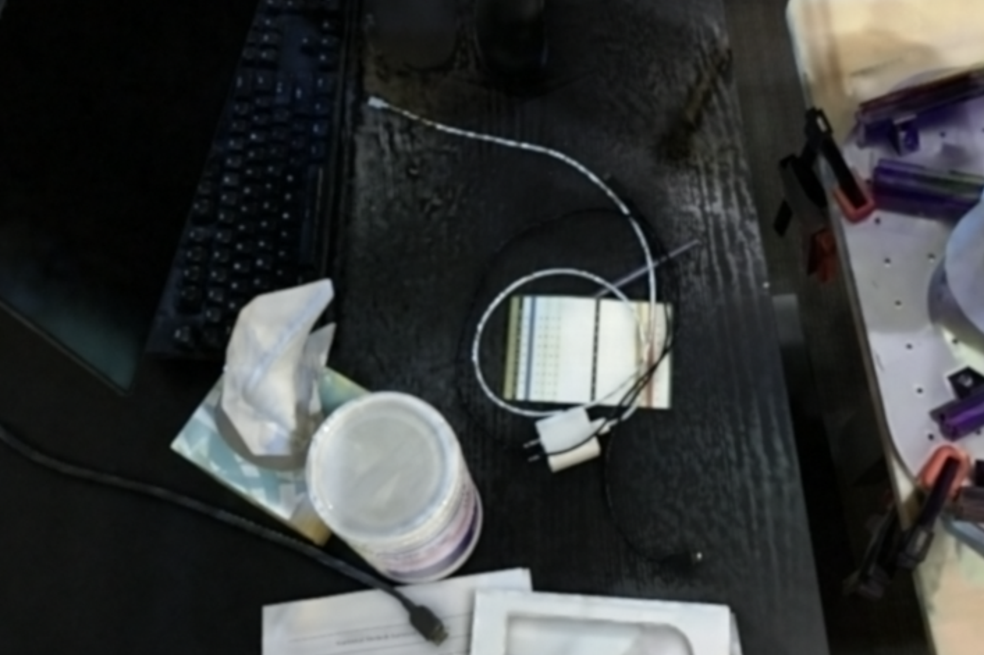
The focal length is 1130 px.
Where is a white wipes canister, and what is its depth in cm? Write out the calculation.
Position in the image: (419, 480)
Edges: (345, 540), (453, 432)
Apparent span = sqrt((453 - 345)^2 + (540 - 432)^2) = 153 px
Physical span: about 10.1 cm
Distance from the camera = focal length * physical span / apparent span = 1130 * 10.1 / 153 = 74.6 cm
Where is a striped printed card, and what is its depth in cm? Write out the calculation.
Position in the image: (593, 334)
Edges: (571, 401), (577, 296)
Apparent span = sqrt((577 - 571)^2 + (401 - 296)^2) = 105 px
Physical span: about 9.6 cm
Distance from the camera = focal length * physical span / apparent span = 1130 * 9.6 / 105 = 103.3 cm
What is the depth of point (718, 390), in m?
1.006
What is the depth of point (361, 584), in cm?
94.4
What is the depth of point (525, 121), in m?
1.120
